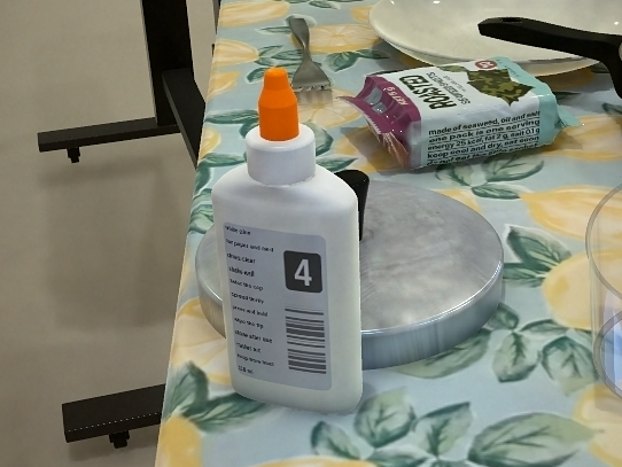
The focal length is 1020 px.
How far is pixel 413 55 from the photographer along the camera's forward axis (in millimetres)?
763

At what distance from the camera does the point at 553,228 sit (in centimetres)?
56.4

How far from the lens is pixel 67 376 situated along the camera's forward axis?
1.72 metres

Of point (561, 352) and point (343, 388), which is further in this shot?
point (561, 352)

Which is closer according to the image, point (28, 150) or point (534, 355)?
point (534, 355)

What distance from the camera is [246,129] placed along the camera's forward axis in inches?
27.82

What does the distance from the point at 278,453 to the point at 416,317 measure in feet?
0.30

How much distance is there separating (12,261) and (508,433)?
70.18 inches

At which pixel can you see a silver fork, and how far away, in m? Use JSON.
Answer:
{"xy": [303, 82], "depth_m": 0.772}

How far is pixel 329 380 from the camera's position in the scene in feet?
1.38

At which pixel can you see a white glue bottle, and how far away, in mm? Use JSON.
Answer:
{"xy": [302, 235], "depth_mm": 390}

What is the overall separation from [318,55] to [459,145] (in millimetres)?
237

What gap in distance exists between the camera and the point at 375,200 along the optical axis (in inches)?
21.65

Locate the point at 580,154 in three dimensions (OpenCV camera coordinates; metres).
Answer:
(0.172, -0.051, 0.650)

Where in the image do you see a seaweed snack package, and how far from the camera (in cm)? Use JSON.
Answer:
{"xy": [467, 124], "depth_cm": 62.4}

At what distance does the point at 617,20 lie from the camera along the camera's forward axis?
825 mm

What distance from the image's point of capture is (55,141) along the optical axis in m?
2.38

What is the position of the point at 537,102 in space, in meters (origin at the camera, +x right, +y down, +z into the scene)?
(0.141, -0.081, 0.634)

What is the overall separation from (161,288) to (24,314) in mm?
252

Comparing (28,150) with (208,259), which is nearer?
(208,259)
